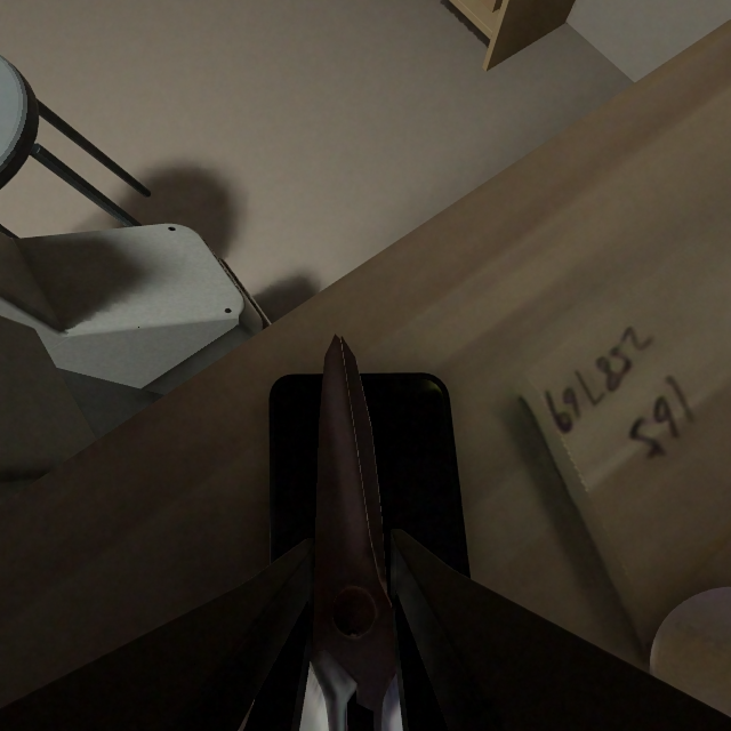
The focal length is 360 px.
estimated depth of the point at [345, 96] ... 44 inches
lens-to-point at [174, 358] distance ... 22 inches
the point at [305, 270] camera range ... 39 inches
the point at [255, 705]-to-point at [145, 131] depth gap ... 40 inches
farthest of the point at [174, 59] and the point at [385, 476] ... the point at [174, 59]
